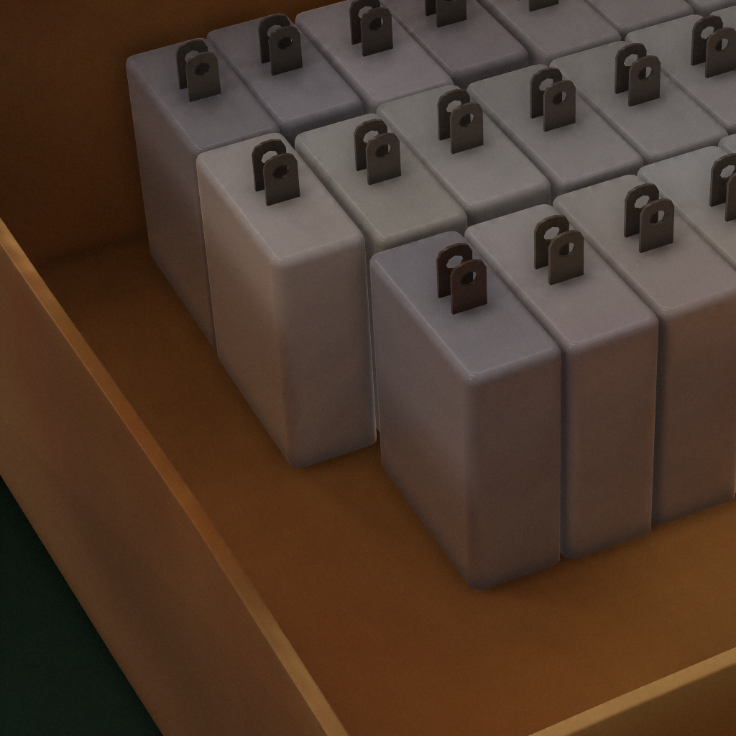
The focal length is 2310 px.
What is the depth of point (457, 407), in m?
0.492
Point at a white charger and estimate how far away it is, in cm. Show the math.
Pixel: (248, 203)
Edges: (272, 133), (310, 464)
Span in pixels = √((310 - 272)² + (464 - 133)²) = 333 px
Actual span ≈ 8.0 cm
Distance from the camera = focal length × actual span / span in pixels = 2310 × 8.0 / 333 = 55.5 cm
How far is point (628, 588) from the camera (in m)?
0.518
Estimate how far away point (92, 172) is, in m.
0.618
